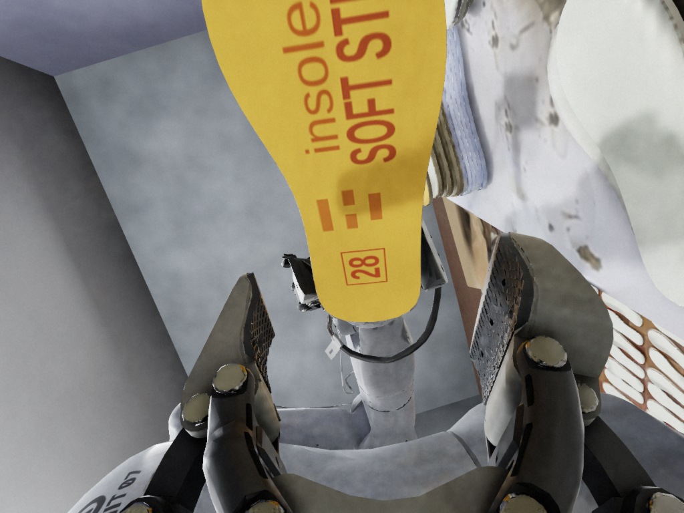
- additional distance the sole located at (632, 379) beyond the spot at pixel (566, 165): 121.3 cm
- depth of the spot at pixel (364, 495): 32.2 cm
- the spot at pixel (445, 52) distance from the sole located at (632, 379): 185.5 cm
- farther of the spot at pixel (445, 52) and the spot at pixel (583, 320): The spot at pixel (445, 52)
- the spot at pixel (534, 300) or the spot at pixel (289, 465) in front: The spot at pixel (534, 300)
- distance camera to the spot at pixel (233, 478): 6.3 cm
